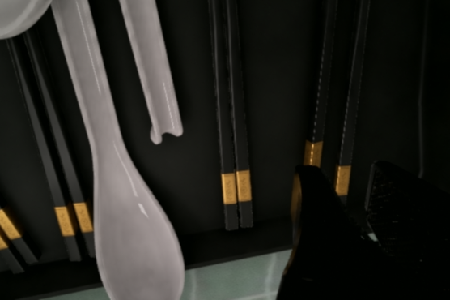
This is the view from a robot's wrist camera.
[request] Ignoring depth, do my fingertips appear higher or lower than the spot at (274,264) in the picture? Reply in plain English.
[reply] In the picture, the fingertips appear higher than the spot at (274,264).
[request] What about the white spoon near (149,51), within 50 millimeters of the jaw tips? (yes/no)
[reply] No
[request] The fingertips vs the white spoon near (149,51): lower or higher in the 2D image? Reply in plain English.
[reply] The fingertips are lower in the 2D image.
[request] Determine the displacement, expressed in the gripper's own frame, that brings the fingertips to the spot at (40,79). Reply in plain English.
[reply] You'd move 116 millimeters left, 30 millimeters up and 44 millimeters forward.
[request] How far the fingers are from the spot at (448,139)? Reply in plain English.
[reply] My estimate: 79 millimeters.
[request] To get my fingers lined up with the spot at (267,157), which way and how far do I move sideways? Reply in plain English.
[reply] Probably 19 millimeters left.
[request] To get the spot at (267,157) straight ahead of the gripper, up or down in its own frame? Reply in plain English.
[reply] In gripper coordinates, pointing straight at the spot at (267,157) requires the gripper to move down.
